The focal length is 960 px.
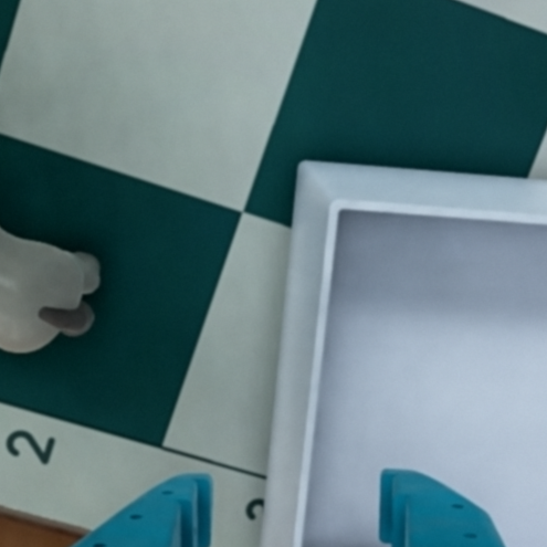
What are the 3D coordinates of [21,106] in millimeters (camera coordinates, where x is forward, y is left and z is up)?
(198, 53, 35)

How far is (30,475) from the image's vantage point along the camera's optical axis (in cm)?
21.9

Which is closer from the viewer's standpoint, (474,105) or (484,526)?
(484,526)

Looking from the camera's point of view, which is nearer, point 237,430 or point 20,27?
point 20,27

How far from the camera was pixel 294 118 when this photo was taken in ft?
0.668

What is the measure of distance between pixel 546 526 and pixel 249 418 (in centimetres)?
7.6

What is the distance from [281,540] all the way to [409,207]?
0.073 m

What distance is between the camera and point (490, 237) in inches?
8.32

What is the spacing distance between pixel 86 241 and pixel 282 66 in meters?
0.056

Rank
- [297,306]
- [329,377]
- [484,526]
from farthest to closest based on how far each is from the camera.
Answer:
[329,377], [297,306], [484,526]

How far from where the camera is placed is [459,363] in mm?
218

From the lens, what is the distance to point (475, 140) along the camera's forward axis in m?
0.208

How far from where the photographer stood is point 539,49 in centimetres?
20.4

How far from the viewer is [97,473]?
0.722 feet

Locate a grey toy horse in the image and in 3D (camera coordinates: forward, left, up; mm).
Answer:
(34,300), at (168, 42, -5)

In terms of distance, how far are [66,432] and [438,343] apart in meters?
0.086

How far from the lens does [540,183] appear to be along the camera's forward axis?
203 millimetres

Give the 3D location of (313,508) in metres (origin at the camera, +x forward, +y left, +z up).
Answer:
(0.224, -0.009, -0.055)
